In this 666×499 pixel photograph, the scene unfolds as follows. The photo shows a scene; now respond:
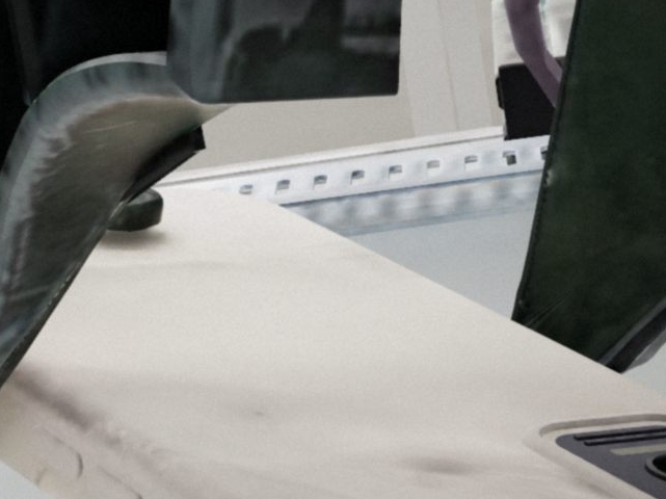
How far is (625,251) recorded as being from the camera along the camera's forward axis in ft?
1.383

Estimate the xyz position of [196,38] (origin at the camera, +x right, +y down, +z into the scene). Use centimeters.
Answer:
(-1.1, -1.8, 27.9)

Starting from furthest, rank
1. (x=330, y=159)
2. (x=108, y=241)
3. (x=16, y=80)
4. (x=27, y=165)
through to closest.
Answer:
1. (x=330, y=159)
2. (x=108, y=241)
3. (x=16, y=80)
4. (x=27, y=165)

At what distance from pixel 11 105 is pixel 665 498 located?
82 mm

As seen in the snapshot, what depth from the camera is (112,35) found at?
0.317m

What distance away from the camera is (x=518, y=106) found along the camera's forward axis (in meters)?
1.032

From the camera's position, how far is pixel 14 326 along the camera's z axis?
35.6cm

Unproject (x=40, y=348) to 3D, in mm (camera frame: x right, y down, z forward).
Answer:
(-35, 12, 391)

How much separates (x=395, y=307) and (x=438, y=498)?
0.074 m

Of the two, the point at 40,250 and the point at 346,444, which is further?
the point at 346,444

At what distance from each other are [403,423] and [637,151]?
61mm

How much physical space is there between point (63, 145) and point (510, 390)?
0.307ft

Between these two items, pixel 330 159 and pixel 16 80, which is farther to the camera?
pixel 330 159

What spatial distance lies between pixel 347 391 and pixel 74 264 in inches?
2.00

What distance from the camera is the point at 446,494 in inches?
13.94

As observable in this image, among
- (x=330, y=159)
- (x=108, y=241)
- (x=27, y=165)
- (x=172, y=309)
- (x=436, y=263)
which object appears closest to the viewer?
(x=27, y=165)

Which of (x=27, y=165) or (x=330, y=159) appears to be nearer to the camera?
(x=27, y=165)

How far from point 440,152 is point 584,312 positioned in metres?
0.594

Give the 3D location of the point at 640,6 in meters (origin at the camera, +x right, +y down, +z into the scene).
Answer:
(0.039, -0.031, 0.418)

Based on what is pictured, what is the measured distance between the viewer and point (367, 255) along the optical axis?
17.64 inches

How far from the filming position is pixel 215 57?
0.921 ft

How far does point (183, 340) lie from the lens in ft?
1.313

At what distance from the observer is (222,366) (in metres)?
0.391
